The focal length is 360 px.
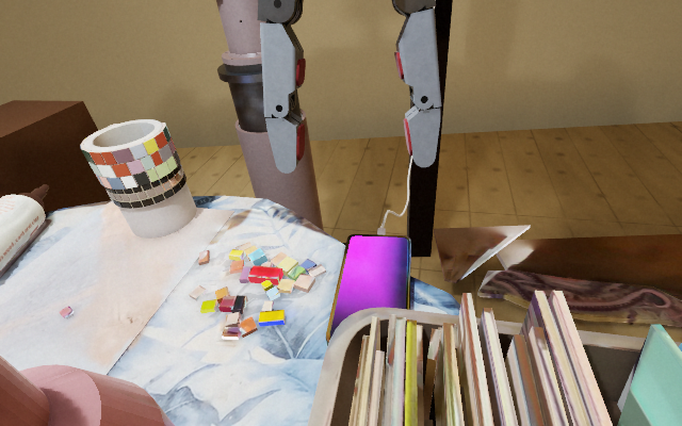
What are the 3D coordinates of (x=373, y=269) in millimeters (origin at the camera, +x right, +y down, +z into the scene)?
(38, 67, 421)

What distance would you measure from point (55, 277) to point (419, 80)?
51.4cm

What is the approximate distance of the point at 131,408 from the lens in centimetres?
11.7

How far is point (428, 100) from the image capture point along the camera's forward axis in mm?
293

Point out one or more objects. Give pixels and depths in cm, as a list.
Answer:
- mosaic pot (150, 192): 47.8 cm
- tile slab (449, 382): 21.6 cm

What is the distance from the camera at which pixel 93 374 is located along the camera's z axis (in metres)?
0.120

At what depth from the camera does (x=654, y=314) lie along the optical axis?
4.017 feet

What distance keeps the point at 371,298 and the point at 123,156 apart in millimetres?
346

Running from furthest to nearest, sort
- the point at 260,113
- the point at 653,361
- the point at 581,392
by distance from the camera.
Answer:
the point at 260,113 > the point at 653,361 > the point at 581,392

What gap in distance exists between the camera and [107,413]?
107 millimetres

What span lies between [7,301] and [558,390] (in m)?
0.588

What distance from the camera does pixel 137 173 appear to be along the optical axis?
1.500 feet

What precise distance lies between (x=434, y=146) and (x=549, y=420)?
20.9 centimetres

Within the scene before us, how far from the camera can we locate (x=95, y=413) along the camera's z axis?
0.104 meters

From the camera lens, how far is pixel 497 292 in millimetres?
1360

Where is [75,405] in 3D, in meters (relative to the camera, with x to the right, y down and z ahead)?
(-0.077, 0.056, 0.104)

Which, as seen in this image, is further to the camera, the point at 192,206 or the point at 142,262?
the point at 192,206

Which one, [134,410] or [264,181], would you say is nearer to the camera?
[134,410]
